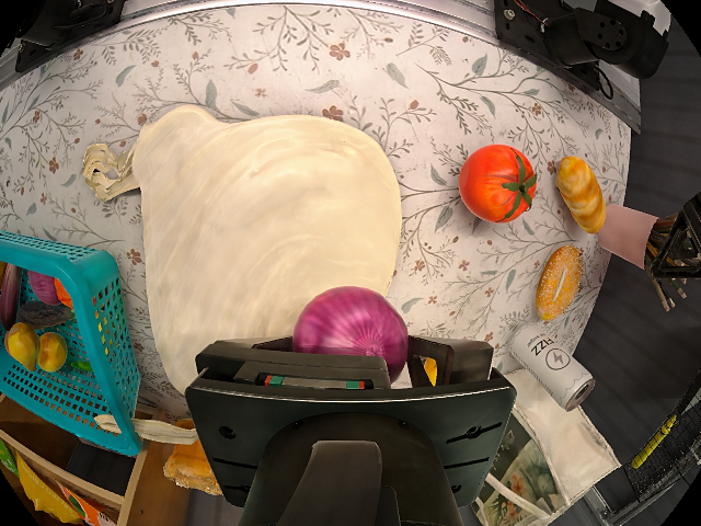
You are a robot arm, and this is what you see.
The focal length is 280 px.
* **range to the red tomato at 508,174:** 20.0 cm
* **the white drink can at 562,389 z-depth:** 24.9 cm
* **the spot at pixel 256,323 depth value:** 25.1 cm
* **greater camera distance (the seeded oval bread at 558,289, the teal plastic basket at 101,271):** the seeded oval bread
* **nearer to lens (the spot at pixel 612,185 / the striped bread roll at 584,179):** the striped bread roll at 584,179
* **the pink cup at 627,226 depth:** 27.0 cm
